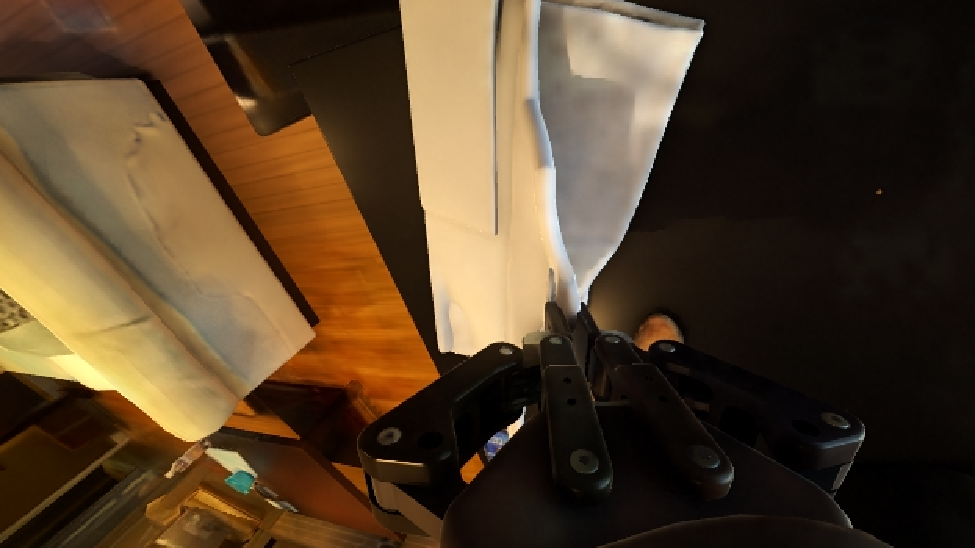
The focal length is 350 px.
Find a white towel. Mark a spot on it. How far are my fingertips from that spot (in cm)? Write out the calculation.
Where the fingertips would meet: at (564, 319), depth ~ 17.4 cm
White towel: at (551, 82), depth ~ 19.2 cm
Forward = object depth - fingertip depth = 19.2 - 17.4 = 1.8 cm
Right of the fingertips ~ -0.4 cm
Down from the fingertips ~ -12.9 cm
Straight-line distance = sqrt(forward**2 + right**2 + down**2) = sqrt(1.8**2 + (-0.4)**2 + (-12.9)**2) = 13.0 cm
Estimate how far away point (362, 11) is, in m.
0.480
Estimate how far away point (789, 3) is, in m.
0.161
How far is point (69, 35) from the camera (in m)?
1.145
